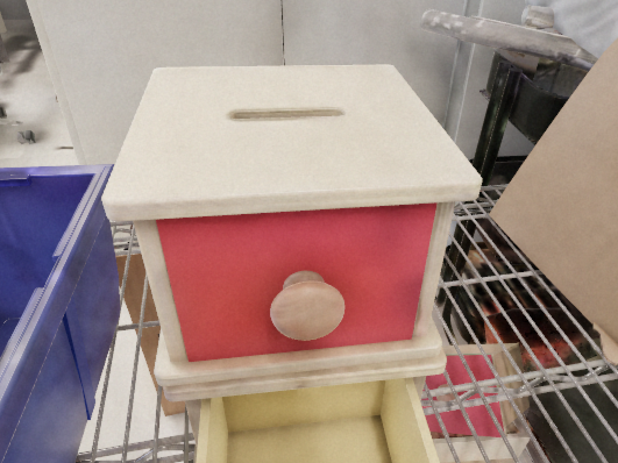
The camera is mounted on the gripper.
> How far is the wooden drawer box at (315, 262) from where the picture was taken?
8.5 inches
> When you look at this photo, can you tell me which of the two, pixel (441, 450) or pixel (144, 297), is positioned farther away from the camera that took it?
pixel (441, 450)
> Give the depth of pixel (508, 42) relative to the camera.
33.6 inches
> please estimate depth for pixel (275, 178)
7.6 inches
